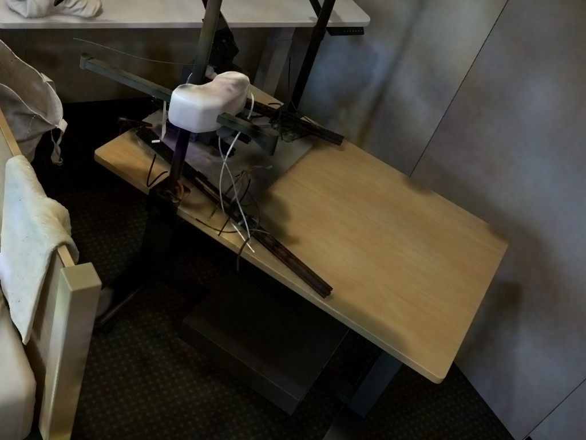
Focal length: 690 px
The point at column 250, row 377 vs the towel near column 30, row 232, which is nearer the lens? The towel near column 30, row 232.
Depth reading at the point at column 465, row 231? 2.13 m.
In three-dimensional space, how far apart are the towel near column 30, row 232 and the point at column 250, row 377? 1.06 m.
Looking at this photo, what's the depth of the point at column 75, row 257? 1.35 m.
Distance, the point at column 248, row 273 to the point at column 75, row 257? 1.17 m.
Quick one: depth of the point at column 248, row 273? 2.49 m.
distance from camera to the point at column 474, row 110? 2.49 m.
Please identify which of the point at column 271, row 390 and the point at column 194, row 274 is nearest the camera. The point at column 271, row 390.
